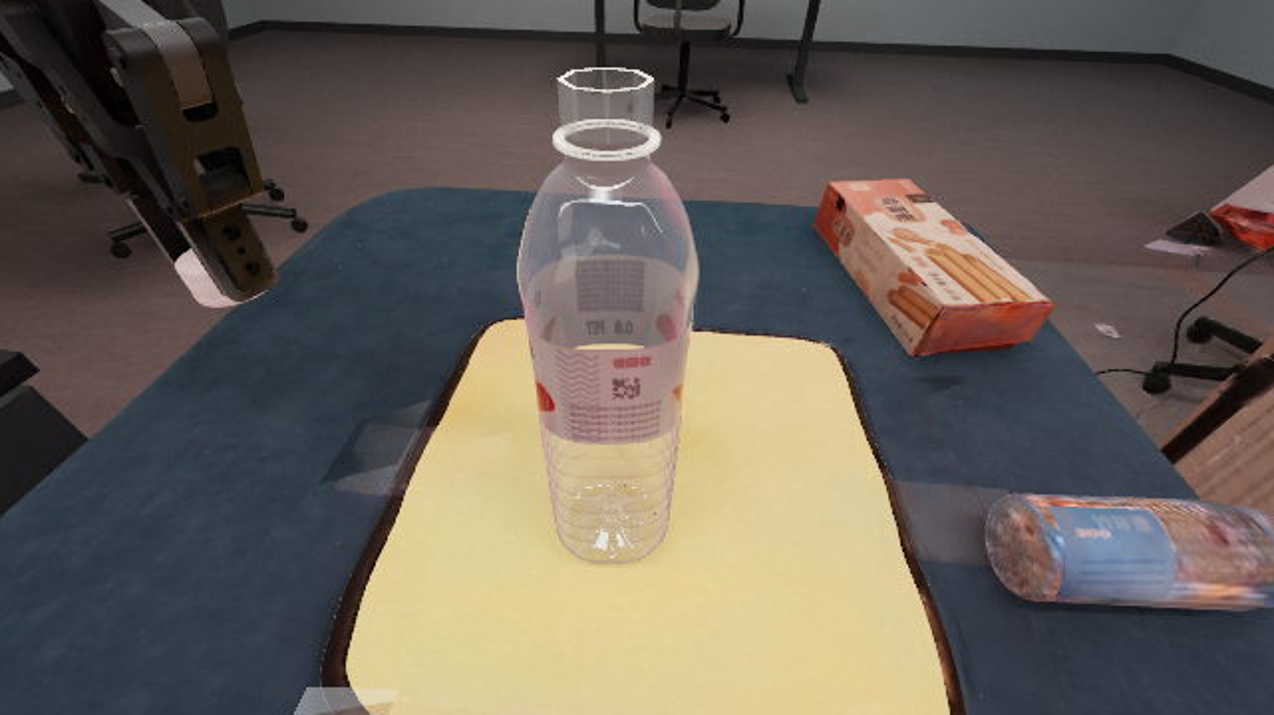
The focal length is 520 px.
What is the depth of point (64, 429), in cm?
39.8
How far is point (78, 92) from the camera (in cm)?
15.9
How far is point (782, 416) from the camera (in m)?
0.36
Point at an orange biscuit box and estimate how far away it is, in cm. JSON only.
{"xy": [943, 263], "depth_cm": 42.0}
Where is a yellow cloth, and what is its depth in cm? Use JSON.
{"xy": [794, 640], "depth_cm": 24.9}
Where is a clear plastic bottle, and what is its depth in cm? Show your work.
Pixel: (1157, 571)
Endpoints: (1130, 605), (1136, 498)
Size in the image = √((1136 - 1130)² + (605 - 498)²) = 107 px
Real size ≈ 5.1 cm
Distance = focal length · real size / size in the image = 520 · 5.1 / 107 = 24.8 cm
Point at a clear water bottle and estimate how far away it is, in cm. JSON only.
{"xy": [589, 265], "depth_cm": 15.1}
